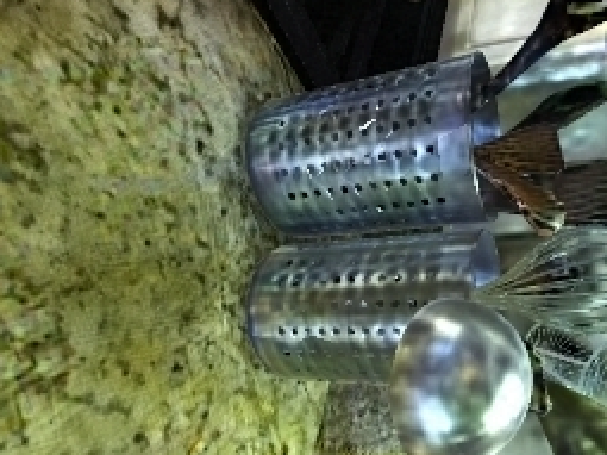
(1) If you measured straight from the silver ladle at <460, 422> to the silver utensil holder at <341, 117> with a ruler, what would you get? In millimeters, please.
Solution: 234 mm.
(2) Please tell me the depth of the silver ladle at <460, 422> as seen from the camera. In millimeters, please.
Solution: 173 mm.
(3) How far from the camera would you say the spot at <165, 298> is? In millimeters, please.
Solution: 311 mm.
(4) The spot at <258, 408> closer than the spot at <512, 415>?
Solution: No.
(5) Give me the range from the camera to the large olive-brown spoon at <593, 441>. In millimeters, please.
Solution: 219 mm.
